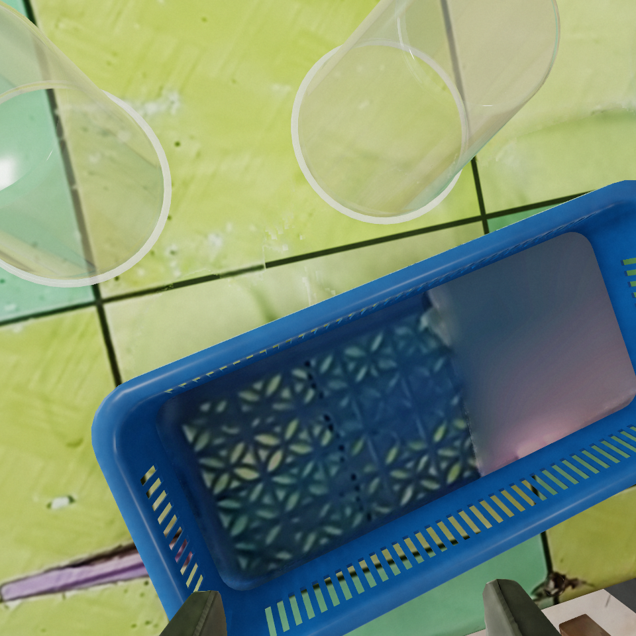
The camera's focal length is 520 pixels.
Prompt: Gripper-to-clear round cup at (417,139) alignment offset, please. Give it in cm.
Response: The offset is 3.1 cm right and 6.2 cm up.

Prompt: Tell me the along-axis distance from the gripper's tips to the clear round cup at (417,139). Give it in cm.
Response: The clear round cup at (417,139): 16.3 cm.

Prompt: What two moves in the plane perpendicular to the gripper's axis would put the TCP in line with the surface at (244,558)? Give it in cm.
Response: Aligning the claw with the surface at (244,558) in the end effector's frame takes 5.2 cm left and 16.5 cm down.

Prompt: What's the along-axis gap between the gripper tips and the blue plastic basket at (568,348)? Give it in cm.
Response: Looks like 23.4 cm.

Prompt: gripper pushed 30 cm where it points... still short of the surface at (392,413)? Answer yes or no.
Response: No

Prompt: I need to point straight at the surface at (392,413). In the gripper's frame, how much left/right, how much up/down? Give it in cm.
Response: The alignment correction needed for the surface at (392,413) in the end effector's frame is 3.3 cm right and 9.7 cm down.

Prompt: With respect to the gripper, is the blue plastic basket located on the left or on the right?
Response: Easy: right.

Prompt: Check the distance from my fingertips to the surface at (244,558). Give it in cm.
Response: 23.0 cm, roughly.

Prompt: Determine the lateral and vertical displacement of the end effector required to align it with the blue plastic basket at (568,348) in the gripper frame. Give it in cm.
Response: The in-plane displacement from the gripper axis to the blue plastic basket at (568,348) amounts to 14.7 cm right and 7.1 cm down.

